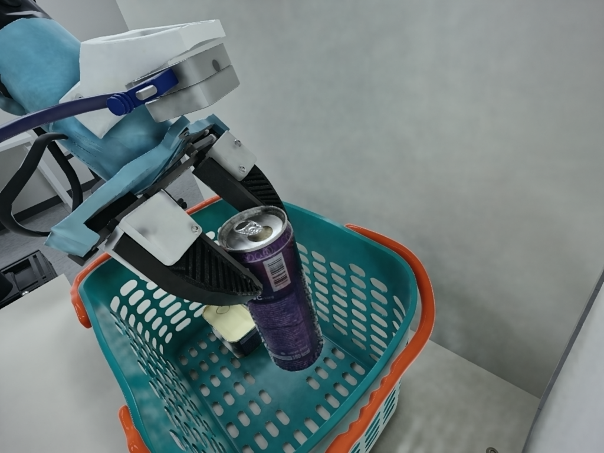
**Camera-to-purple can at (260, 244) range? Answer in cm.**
about 22 cm

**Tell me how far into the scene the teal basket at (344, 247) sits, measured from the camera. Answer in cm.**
about 36 cm

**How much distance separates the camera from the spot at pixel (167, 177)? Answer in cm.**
about 22 cm

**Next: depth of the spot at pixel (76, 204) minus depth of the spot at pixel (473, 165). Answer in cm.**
about -7 cm

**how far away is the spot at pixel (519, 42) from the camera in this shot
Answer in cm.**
about 21 cm

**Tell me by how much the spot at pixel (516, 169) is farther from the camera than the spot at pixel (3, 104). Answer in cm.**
about 7 cm

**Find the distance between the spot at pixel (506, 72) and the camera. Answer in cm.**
about 22 cm

